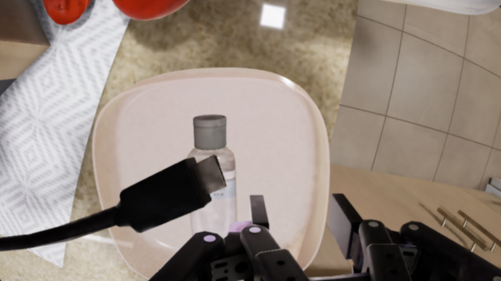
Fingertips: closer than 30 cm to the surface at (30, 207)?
yes
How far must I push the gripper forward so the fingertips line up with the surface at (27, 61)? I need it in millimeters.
44 mm
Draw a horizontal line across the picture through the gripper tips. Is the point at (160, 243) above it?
no
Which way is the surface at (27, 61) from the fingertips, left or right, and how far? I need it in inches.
7.7 in to the left
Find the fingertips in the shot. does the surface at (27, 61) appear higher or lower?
higher
